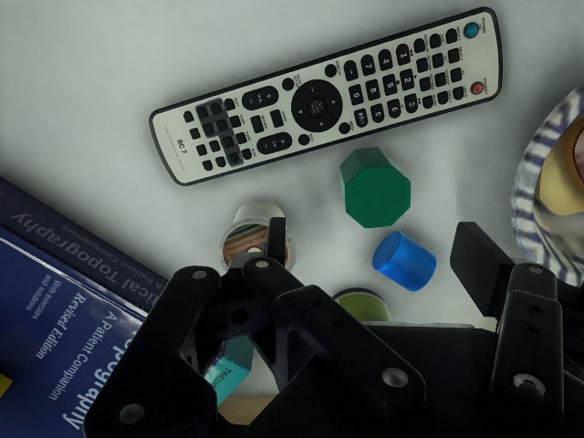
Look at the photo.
I need the width of the silver black remote at 389,72. Answer: 0.050 m.
Ignore everything else; how wide is the blue toy block at 416,271? Answer: 0.042 m.
What's the z-distance of the green octagonal block at 376,173 from the camera? Answer: 0.224 m.
From the camera, how far is the silver black remote at 389,72? Answer: 0.221 m.
I'm curious how long the silver black remote at 389,72 is. Answer: 0.206 m.
